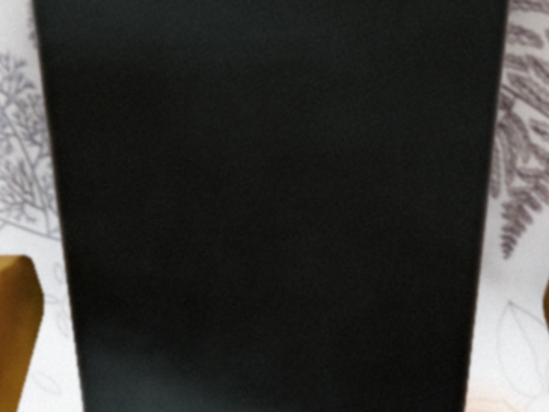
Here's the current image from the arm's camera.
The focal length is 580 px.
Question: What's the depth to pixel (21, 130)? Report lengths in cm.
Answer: ~12.0cm

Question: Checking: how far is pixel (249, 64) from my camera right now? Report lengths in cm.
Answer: ~8.2cm

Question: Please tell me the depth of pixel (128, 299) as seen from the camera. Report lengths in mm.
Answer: ~94mm

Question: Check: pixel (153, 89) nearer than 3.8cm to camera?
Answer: no

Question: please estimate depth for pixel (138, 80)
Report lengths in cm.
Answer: ~8.3cm

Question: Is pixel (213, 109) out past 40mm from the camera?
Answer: yes

